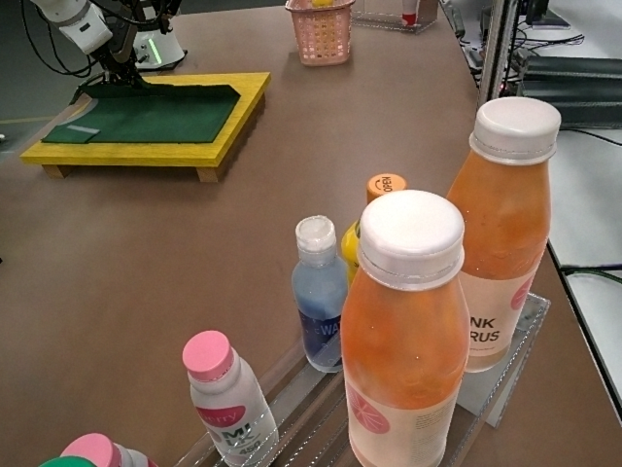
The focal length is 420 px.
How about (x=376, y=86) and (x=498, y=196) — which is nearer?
(x=498, y=196)

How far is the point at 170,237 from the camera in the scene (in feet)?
2.523

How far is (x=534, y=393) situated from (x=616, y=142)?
63.1 cm

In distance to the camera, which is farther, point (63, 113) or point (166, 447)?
point (63, 113)

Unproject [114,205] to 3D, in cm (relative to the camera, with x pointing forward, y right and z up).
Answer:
(86.5, -40.4, 5.7)

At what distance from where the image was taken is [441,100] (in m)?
1.060

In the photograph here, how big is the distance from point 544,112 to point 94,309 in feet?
2.171

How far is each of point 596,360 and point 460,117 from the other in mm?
634

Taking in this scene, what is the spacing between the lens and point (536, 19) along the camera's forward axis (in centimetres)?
138.3

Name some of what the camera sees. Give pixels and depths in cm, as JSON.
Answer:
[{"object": "polo shirt", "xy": [114, 123], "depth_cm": 98.2}, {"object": "pink basket", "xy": [297, 15], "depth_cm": 120.2}, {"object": "board", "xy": [201, 156], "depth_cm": 83.4}]

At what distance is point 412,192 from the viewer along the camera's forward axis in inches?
6.85

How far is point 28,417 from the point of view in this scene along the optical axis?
1.747ft

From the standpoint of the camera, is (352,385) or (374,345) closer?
(374,345)

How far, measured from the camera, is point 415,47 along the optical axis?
4.451 ft

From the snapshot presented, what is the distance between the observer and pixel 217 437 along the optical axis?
1.285 feet

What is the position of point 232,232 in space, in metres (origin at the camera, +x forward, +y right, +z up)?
(0.763, -0.142, 0.003)

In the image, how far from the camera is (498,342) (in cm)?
29.8

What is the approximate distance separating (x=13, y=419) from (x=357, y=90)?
1.017 m
